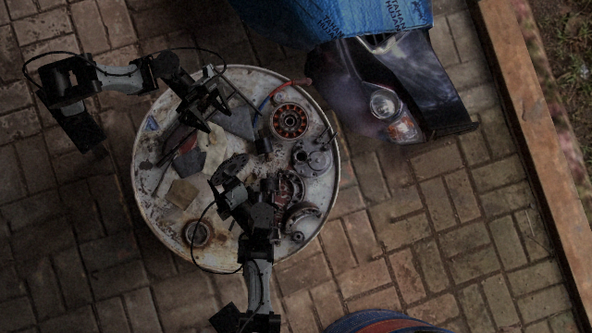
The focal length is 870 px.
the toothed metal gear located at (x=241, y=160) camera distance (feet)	7.2
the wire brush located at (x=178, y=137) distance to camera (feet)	7.6
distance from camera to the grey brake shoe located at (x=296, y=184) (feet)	7.7
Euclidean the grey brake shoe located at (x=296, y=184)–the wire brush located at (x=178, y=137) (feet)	1.1
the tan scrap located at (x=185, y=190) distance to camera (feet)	7.6
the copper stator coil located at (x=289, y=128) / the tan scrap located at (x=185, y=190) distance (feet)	1.1
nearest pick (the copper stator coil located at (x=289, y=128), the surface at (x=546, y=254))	copper stator coil located at (x=289, y=128)
